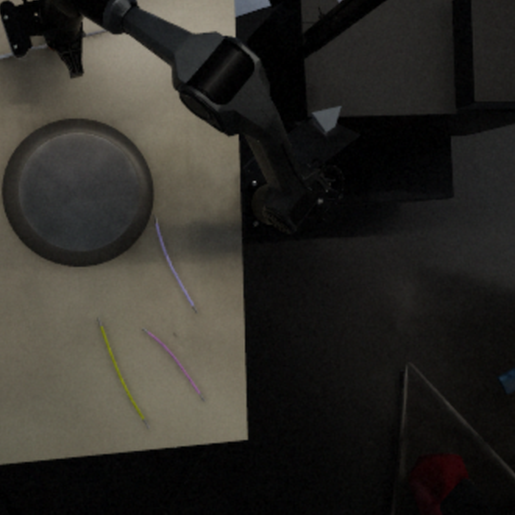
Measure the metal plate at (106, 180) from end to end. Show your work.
True size ~ 25.1 cm
Edge pixels: (24, 139), (131, 246)
Size in the image = sqrt((131 - 24)**2 + (246 - 139)**2) = 151 px
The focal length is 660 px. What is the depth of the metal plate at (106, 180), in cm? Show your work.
Distance from the camera = focal length * true size / size in the image = 660 * 25.1 / 151 = 109.7 cm
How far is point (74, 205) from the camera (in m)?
1.10
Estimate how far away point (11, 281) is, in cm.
110.1
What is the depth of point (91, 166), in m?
1.11
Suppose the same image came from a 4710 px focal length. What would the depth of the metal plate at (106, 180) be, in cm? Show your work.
Distance from the camera = focal length * true size / size in the image = 4710 * 25.1 / 151 = 782.9 cm
